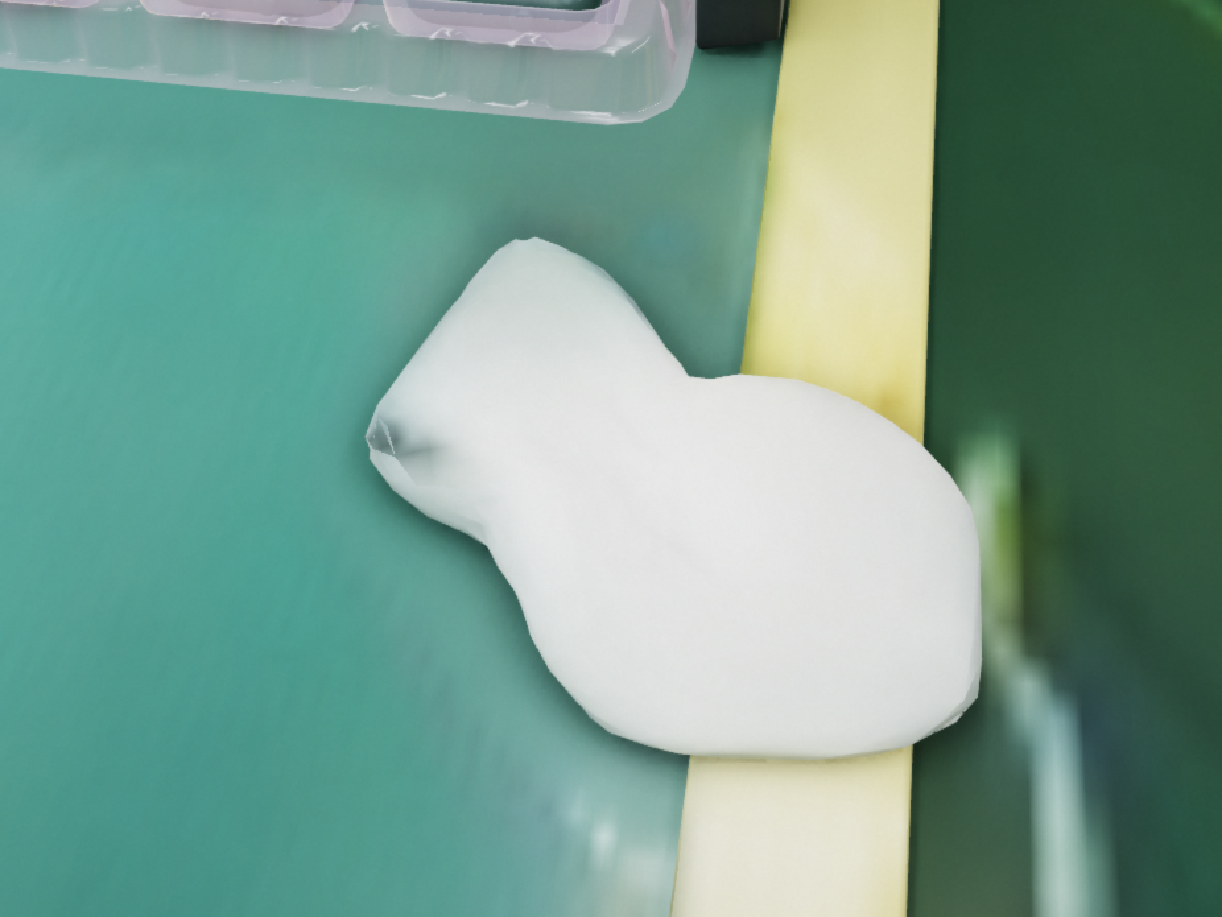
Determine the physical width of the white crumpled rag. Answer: 63 millimeters
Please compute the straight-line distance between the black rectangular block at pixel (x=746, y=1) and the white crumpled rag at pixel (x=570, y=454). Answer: 121 millimeters
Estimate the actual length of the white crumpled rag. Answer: 107 millimeters
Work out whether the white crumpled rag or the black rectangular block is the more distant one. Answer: the black rectangular block
